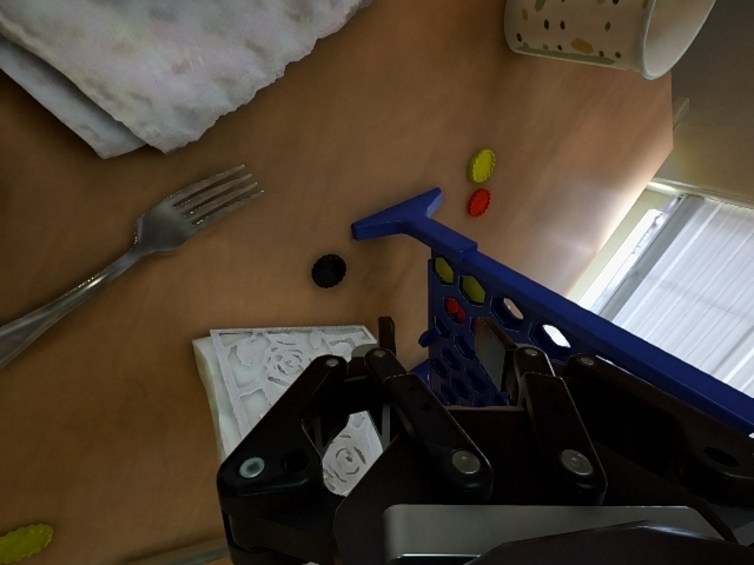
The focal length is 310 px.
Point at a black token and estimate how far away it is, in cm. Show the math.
Position in the image: (330, 264)
Opposite edges: (315, 284), (341, 258)
Apparent size = √((341 − 315)² + (284 − 258)²) = 37 px
Actual size ≈ 3.2 cm
Depth = focal length × actual size / apparent size = 310 × 3.2 / 37 = 26.8 cm
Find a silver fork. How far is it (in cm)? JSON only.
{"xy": [152, 236], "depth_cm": 18.2}
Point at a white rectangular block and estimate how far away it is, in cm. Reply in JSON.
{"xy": [246, 349], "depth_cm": 23.5}
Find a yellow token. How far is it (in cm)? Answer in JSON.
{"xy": [15, 542], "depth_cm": 22.8}
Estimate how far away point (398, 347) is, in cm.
40.3
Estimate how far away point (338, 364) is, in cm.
11.5
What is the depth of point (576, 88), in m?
0.346
